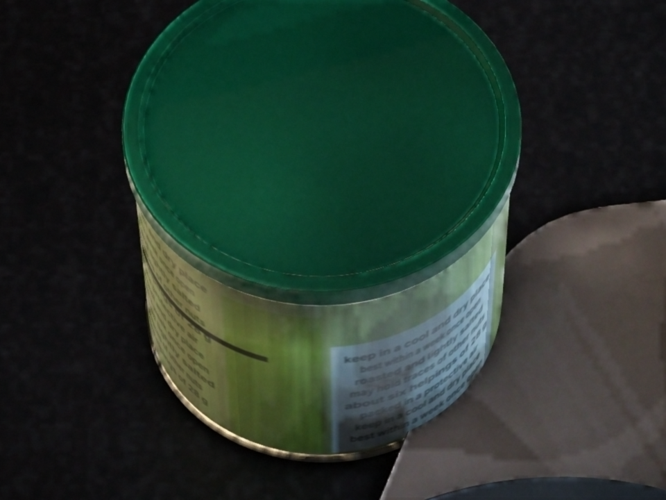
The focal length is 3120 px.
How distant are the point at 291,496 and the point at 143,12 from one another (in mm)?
143

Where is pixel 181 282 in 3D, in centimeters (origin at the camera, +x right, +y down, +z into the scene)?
(-3.3, 0.7, 67.4)

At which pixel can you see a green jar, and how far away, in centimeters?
(372, 226), 65.9 centimeters

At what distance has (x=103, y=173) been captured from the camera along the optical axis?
0.757 meters

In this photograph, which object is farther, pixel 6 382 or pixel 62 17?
pixel 62 17

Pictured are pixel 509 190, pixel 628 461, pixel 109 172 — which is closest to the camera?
pixel 509 190

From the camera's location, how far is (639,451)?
0.711 m

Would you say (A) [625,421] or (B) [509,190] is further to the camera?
(A) [625,421]

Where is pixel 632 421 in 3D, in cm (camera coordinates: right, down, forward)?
(6.9, 3.9, 71.5)

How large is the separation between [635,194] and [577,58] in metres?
0.042

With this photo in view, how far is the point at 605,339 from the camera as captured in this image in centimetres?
72.6

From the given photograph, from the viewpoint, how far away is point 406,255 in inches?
25.80

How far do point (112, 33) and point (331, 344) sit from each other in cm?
14.4

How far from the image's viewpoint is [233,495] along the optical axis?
0.709 meters

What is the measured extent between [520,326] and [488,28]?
0.092m

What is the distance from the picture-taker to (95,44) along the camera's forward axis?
0.779 meters

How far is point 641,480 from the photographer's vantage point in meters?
0.708

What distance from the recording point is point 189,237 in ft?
2.153
